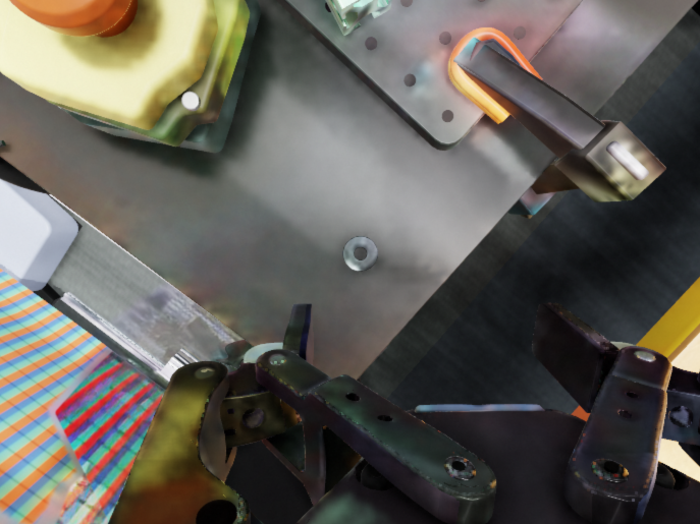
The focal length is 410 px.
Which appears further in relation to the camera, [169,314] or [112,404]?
[169,314]

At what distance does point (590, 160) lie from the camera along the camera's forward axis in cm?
18.2

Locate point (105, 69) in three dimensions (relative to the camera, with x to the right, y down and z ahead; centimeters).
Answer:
(-9.1, -7.1, 15.3)

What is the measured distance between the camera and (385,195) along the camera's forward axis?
0.224 metres

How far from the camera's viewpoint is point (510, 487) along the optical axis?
0.076 meters

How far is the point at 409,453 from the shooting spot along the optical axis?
7.4 centimetres

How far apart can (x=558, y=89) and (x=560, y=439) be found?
0.196 metres

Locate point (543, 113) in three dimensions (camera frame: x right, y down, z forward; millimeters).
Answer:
(84, -65, 186)

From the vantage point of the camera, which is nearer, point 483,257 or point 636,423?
point 636,423

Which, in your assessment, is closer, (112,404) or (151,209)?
(151,209)

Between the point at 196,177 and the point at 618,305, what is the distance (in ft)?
3.978

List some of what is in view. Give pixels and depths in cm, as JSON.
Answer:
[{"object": "washer", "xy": [355, 266], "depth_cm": 22.5}]

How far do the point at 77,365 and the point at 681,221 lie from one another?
1.469 metres

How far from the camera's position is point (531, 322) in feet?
3.666

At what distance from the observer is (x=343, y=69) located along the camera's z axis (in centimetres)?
21.6

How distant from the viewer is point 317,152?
0.220 m

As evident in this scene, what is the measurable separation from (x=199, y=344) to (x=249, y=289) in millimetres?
949

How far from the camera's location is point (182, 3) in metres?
0.152
